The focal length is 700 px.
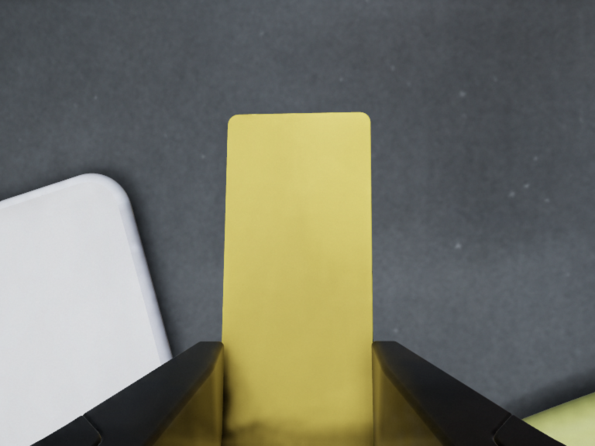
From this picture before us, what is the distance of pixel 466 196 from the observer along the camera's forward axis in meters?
0.221

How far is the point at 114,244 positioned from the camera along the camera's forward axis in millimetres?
231

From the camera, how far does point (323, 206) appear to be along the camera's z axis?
0.386 ft

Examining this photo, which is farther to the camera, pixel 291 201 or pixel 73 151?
pixel 73 151

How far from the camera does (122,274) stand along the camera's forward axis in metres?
0.230

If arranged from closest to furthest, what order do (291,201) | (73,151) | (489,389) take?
1. (291,201)
2. (489,389)
3. (73,151)

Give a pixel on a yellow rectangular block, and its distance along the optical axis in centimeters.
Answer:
(290, 337), 11.3 centimeters

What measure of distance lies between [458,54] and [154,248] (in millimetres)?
118

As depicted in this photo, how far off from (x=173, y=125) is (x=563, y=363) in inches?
5.78

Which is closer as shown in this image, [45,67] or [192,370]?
[192,370]

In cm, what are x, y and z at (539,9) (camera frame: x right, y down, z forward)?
(7.6, -6.7, 22.0)

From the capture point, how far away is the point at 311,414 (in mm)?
110

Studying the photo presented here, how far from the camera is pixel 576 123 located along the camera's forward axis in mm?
216

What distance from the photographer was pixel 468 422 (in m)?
0.078

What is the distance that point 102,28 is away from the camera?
0.242 meters

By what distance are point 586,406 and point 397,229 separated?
0.248ft

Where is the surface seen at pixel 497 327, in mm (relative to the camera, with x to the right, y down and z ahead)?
(62, 32, 217)

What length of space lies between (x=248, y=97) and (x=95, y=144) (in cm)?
5.6
